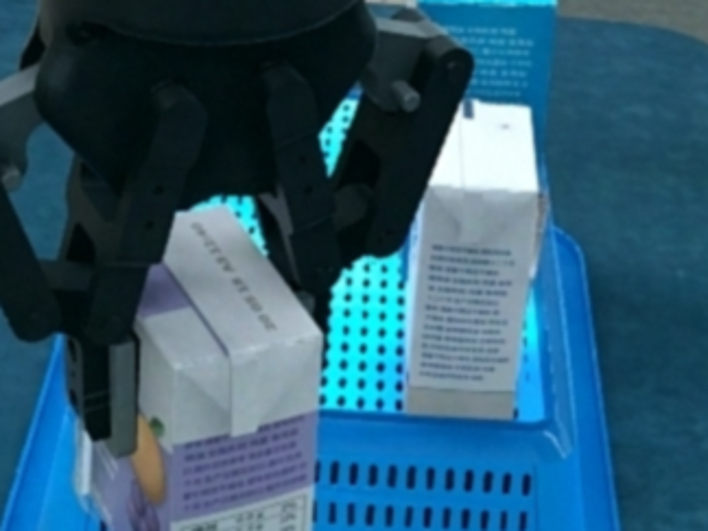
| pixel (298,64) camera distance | 405 millimetres. |
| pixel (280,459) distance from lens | 439 millimetres. |
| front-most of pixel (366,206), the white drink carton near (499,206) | Pixel (366,206). |
